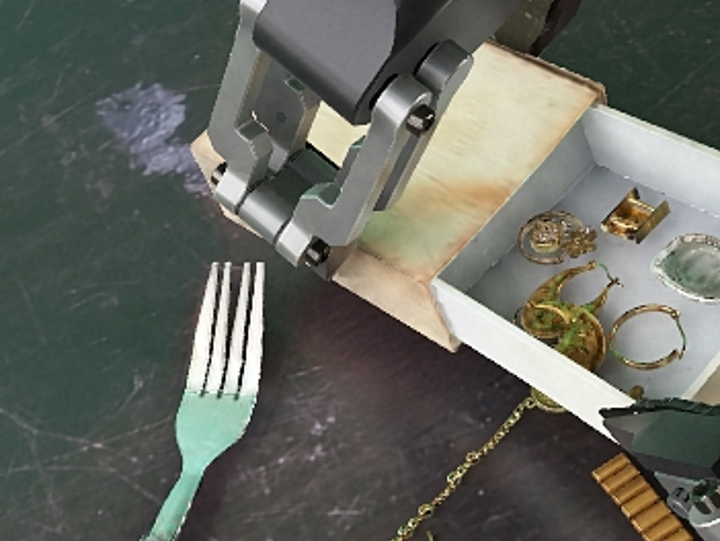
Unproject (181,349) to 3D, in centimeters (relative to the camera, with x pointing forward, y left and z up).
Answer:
(35.9, 5.2, -2.3)

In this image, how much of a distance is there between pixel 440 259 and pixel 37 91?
0.216 m

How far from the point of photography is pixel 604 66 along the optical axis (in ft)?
1.250

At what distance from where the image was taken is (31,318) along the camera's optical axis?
1.251 ft

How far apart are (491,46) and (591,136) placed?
1.41 inches

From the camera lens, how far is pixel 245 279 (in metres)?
0.347

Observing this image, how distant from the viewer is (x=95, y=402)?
1.167 feet

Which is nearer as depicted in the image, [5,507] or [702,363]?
[702,363]

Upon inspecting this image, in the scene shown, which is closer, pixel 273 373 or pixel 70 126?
pixel 273 373

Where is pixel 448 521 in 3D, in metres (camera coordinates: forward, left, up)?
(0.305, -0.022, -0.063)

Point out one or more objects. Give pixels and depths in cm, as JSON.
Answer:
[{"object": "oval disc", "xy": [702, 261], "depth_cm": 28.5}]

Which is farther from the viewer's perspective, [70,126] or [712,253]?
[70,126]

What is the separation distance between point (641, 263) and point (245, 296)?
113 millimetres

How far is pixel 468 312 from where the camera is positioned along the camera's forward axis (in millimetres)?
279

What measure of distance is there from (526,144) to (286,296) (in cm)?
9.5

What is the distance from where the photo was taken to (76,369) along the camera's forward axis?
1.196ft

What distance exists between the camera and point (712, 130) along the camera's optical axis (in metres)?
0.355

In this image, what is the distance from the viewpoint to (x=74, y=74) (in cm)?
44.5
